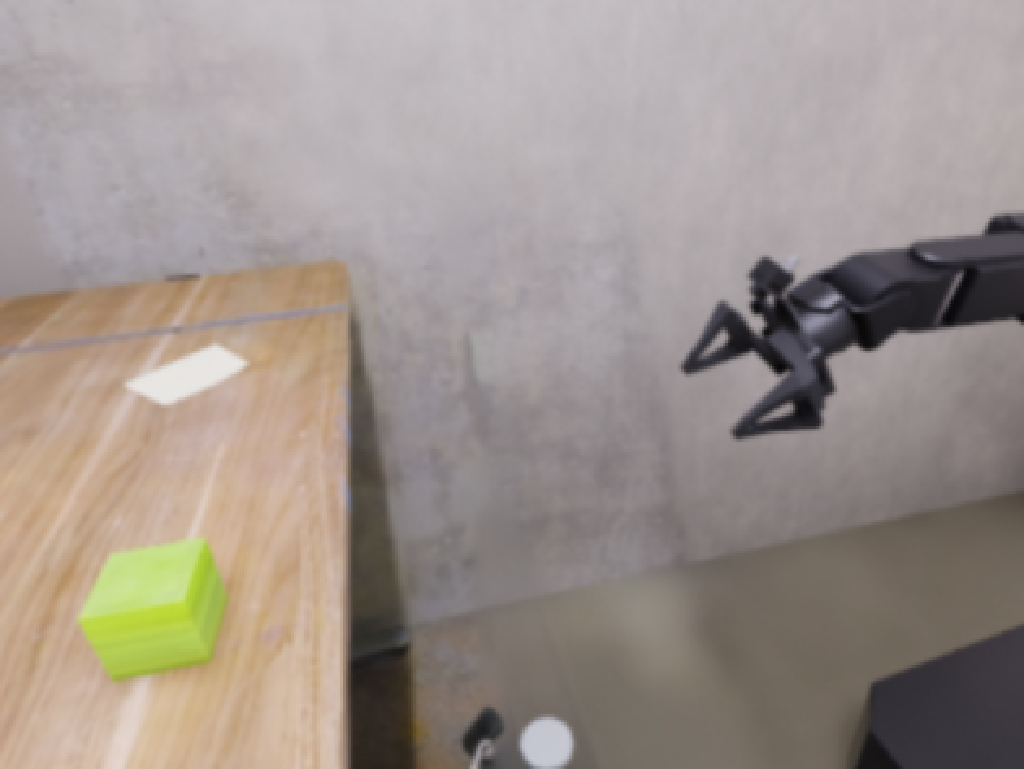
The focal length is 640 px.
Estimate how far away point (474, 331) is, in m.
1.187
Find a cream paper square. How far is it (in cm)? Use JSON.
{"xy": [211, 372], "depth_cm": 71.4}
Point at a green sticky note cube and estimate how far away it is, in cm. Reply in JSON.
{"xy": [141, 617], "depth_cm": 35.9}
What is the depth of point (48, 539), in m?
0.487
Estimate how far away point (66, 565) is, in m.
0.462
